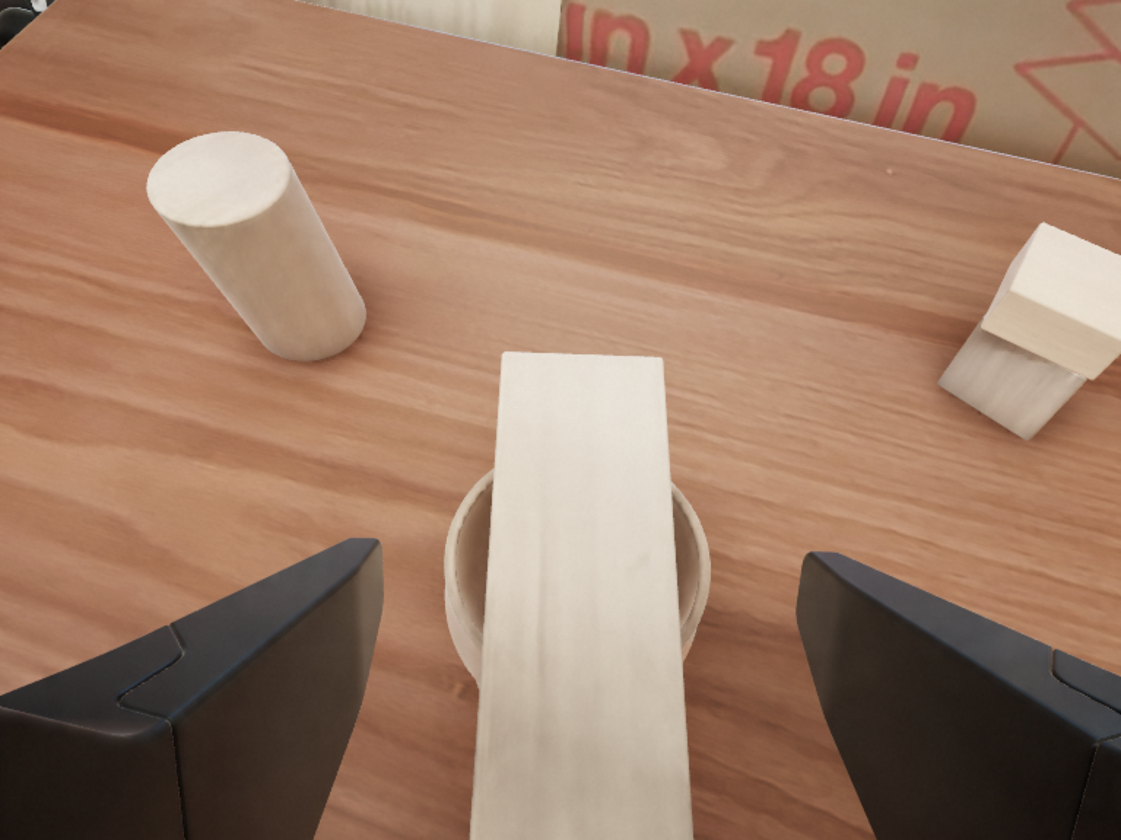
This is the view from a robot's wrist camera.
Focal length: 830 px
**Give your best guess for how wide the wooden cylinder is. [centimeters] No need to be exact.**
Probably around 3 cm.

**Given the wooden rectangular block at (580, 578) and the wooden block at (1058, 299), return the one closer to the camera.**
It's the wooden rectangular block.

**What's the end-to-end length of the wooden cylinder (centimeters)? No need to be exact.**
It comes to about 7 cm.

**Checking: how far is the wooden cube at (1002, 388) from my camera right now (centimeters)? No need to be exact.**
Its depth is about 22 cm.

